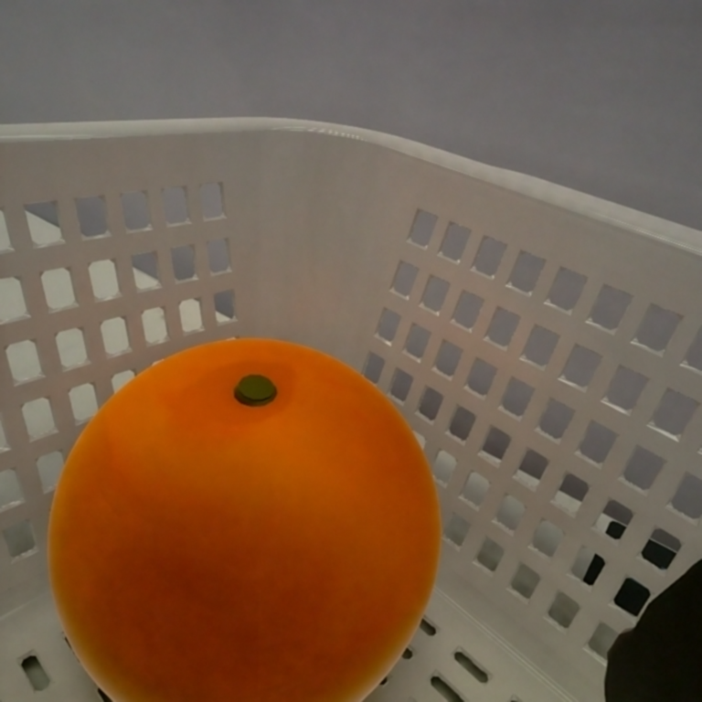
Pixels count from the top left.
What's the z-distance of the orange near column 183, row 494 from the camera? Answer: In camera coordinates, the orange near column 183, row 494 has a depth of 92 millimetres.
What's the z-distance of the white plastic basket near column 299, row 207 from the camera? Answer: In camera coordinates, the white plastic basket near column 299, row 207 has a depth of 172 millimetres.
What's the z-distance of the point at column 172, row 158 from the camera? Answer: In camera coordinates, the point at column 172, row 158 has a depth of 145 millimetres.
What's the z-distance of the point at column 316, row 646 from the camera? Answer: In camera coordinates, the point at column 316, row 646 has a depth of 93 millimetres.
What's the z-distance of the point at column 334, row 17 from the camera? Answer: In camera coordinates, the point at column 334, row 17 has a depth of 230 millimetres.
